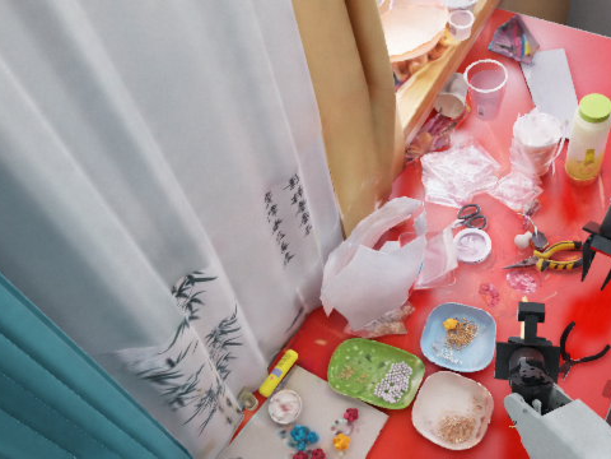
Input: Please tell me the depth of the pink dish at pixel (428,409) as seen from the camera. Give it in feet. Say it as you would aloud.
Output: five feet
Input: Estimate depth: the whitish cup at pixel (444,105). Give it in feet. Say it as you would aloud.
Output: six feet
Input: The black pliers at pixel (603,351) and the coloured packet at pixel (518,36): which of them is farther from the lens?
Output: the coloured packet
